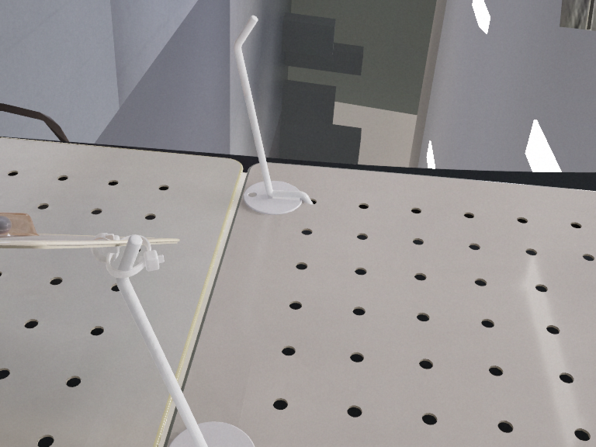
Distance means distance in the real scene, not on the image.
Distance from the spot at pixel (x=517, y=209) to the spot at pixel (x=240, y=366)? approximately 19 cm
From the spot at pixel (x=308, y=251), how far is the spot at pixel (x=438, y=413)? approximately 11 cm
Given the spot at pixel (x=492, y=434) and the spot at pixel (x=244, y=292), return the one farther from the camera. the spot at pixel (x=244, y=292)
is the spot at pixel (x=308, y=251) behind the spot at pixel (x=576, y=393) depth-wise
(Y/N) Y
Which sits further from the lens, the spot at pixel (x=517, y=209) or the spot at pixel (x=240, y=366)? the spot at pixel (x=517, y=209)
Give me the depth of the spot at pixel (x=438, y=413). approximately 28 cm
If you measured straight from the spot at pixel (x=244, y=292) to the spot at pixel (x=576, y=393) with a ruler, what would you get? approximately 15 cm
